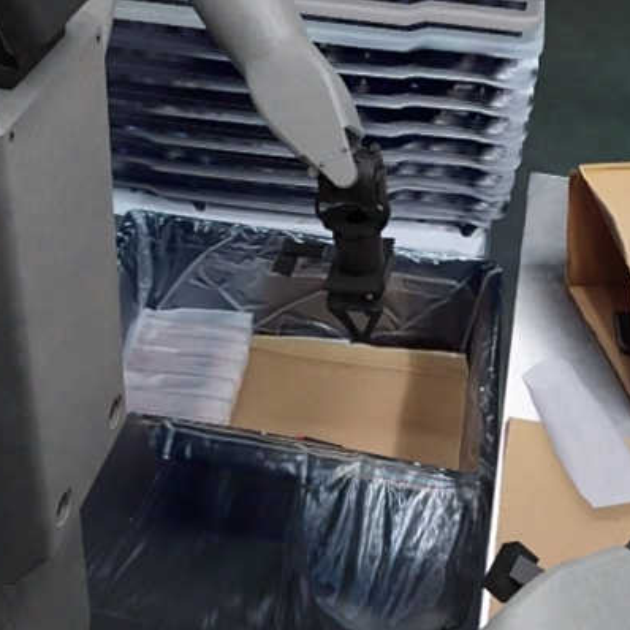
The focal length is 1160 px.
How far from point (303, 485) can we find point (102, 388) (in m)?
0.404

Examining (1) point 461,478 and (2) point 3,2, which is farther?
(1) point 461,478

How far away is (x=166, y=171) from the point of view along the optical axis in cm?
177.1

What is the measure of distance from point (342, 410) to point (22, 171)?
1.013m

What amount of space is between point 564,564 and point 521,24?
37.06 inches

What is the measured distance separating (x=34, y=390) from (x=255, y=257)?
2.879 ft

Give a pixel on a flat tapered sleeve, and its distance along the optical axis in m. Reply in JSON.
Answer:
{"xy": [610, 475], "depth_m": 1.240}

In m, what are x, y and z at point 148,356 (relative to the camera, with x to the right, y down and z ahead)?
(-0.253, 0.063, 1.748)

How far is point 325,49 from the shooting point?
1633 millimetres

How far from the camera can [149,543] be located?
1464mm

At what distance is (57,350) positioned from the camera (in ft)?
2.932

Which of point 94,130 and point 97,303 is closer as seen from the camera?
point 94,130

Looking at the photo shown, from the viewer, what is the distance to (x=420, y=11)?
1542mm

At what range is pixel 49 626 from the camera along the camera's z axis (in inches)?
46.98

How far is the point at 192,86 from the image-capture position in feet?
5.600

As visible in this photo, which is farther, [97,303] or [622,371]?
[622,371]

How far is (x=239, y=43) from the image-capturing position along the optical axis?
128.0 cm

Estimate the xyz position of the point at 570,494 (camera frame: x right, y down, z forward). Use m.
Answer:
(0.272, 0.191, 1.258)
